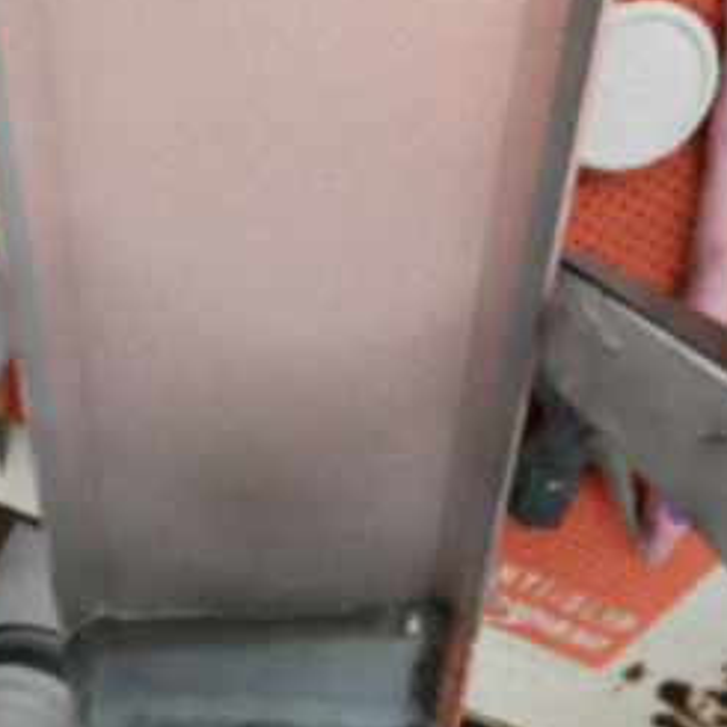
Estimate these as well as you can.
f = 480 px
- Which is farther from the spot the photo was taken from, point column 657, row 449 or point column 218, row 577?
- point column 218, row 577
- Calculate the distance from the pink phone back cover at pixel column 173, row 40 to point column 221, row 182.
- 19mm
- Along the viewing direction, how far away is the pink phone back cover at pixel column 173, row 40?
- 46mm
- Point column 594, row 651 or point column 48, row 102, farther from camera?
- point column 594, row 651
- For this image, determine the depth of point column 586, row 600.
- 199mm
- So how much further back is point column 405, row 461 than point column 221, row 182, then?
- 33mm
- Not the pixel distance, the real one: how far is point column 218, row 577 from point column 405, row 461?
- 41mm
